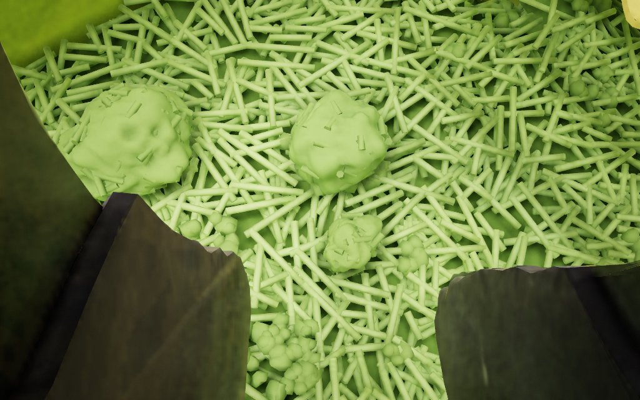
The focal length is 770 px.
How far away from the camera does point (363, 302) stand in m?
0.170

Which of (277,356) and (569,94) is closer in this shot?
(277,356)

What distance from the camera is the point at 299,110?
0.178 metres

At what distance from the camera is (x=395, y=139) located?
0.179 metres

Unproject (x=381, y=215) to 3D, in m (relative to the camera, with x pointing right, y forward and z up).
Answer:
(0.014, 0.176, -0.004)

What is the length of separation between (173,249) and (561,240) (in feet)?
0.452

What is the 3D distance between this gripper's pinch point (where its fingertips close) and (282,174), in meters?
0.062

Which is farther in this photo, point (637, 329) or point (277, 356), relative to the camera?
point (277, 356)

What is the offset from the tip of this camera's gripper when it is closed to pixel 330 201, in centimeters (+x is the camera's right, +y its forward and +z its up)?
(-0.3, 6.3, 0.8)

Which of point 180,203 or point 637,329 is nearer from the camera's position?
point 637,329

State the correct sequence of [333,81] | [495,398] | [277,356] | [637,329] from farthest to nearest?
[333,81]
[277,356]
[495,398]
[637,329]

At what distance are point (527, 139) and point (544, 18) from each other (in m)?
0.036

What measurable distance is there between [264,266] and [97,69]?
0.065 meters

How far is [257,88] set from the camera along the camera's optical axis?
17.9 cm

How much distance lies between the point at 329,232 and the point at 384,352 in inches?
1.13

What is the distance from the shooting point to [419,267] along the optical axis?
175 millimetres

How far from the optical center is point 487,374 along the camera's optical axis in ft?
0.302

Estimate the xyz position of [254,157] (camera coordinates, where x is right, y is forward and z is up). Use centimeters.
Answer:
(-1.5, 17.4, 1.0)

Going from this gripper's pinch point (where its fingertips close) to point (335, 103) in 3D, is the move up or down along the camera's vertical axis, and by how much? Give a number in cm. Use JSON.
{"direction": "up", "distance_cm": 2.9}

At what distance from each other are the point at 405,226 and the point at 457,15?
0.192 ft

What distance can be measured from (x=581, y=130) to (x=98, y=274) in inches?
6.52

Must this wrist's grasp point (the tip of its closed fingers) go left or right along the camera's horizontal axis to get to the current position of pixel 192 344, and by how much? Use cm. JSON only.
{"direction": "left", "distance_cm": 1.7}

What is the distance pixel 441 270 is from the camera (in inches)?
6.92

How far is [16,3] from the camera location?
168mm

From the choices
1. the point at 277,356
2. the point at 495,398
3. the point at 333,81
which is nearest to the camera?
the point at 495,398

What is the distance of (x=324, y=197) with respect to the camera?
0.176m

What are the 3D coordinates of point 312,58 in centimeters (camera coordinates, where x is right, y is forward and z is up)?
(-0.2, 18.8, 3.5)
